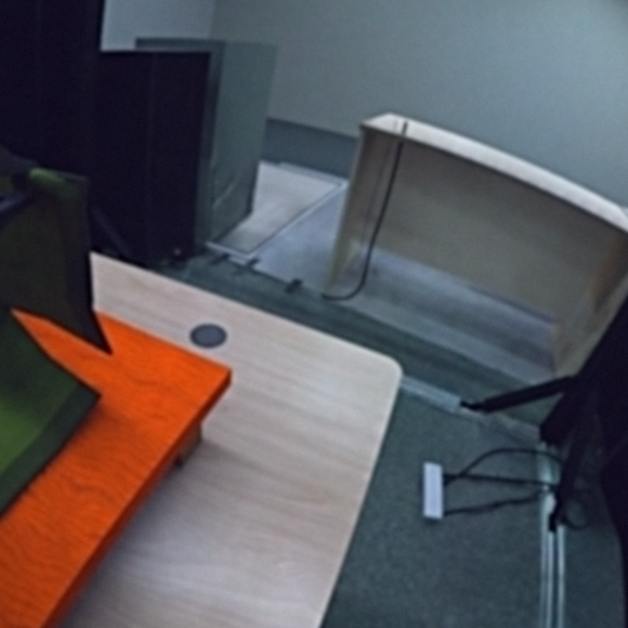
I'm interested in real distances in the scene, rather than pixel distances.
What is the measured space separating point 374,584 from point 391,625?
11.6 cm

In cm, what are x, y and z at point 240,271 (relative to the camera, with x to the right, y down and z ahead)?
(-33.1, -19.6, 192.0)

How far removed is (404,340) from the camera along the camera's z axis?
5.642 ft

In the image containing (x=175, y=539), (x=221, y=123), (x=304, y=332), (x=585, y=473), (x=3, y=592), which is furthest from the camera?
(x=221, y=123)

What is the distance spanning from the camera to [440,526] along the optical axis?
3.409 ft

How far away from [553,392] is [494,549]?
0.56 metres

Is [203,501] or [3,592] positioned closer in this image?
[3,592]

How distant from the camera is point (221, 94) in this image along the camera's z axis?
5.408 feet

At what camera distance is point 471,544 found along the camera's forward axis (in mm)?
1001

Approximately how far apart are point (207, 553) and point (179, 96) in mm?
1602

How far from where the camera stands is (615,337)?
1.06 metres

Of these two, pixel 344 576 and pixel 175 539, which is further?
pixel 344 576

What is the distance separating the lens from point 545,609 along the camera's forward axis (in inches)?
32.31

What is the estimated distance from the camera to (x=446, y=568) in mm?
932

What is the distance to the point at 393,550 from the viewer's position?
0.96m

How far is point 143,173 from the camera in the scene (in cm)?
158.0

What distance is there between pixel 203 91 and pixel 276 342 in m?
1.36

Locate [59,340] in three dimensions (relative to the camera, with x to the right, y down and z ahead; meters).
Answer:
(-0.239, 0.019, 0.352)

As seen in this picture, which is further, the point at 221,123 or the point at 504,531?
the point at 221,123

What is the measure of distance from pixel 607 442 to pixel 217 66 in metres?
2.22

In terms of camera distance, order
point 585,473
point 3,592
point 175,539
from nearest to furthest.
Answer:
point 3,592
point 175,539
point 585,473

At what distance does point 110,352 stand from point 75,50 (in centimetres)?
155.5

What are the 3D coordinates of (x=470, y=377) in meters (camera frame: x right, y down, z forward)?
(0.621, 0.244, 1.602)
